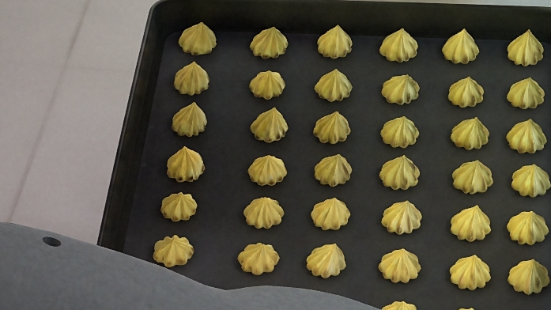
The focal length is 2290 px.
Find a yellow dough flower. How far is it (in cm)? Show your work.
Location: (333, 45)
Edge pixels: (323, 56), (346, 33)
Size in the image = √((346 − 323)² + (56 − 33)²) = 33 px
Physical size ≈ 3.1 cm
Distance from the camera = focal length × physical size ÷ size in the image = 2290 × 3.1 ÷ 33 = 215.1 cm
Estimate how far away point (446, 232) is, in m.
1.953
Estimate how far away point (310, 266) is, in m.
1.907
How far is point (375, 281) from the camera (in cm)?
190.3
